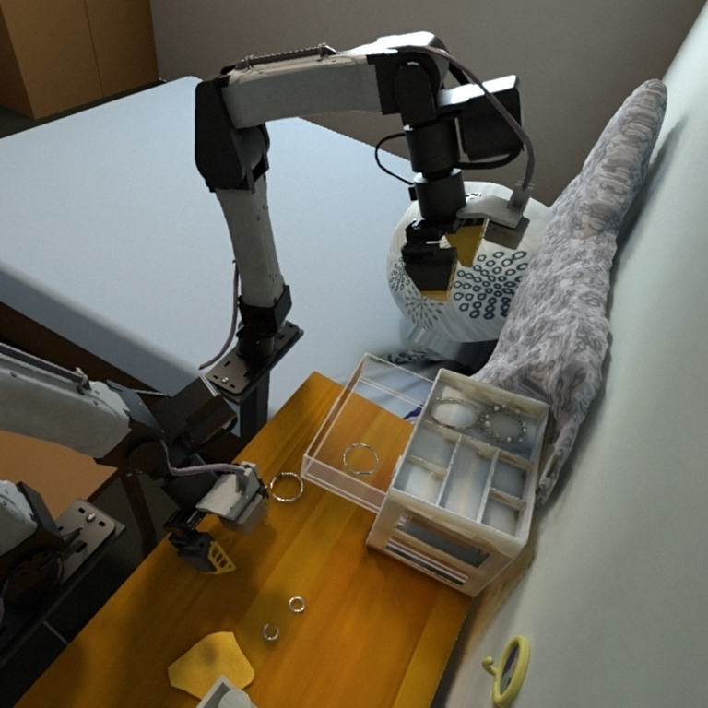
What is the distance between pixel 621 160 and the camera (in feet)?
3.25

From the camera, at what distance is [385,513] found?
0.62m

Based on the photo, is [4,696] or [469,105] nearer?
[469,105]

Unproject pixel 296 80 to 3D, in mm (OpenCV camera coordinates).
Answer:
(-62, -293, 528)

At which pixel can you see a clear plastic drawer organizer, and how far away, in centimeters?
[468, 504], 61.1 centimeters

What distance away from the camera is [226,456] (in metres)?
1.50

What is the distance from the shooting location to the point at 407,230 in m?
0.58

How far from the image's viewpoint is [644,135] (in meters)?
1.02

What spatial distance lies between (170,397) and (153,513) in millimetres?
974

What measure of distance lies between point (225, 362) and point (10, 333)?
50.77 inches

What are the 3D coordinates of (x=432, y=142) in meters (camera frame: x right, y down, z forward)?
(0.085, -0.229, 0.532)

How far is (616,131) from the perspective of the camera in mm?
1049

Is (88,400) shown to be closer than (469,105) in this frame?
Yes

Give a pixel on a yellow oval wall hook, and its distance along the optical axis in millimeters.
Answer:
[506,672], 448 millimeters

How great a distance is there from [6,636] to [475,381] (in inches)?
25.60

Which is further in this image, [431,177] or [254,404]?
[254,404]

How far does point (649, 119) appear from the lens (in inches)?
40.53

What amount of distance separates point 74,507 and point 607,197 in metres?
1.04

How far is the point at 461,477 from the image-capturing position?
63.6 centimetres
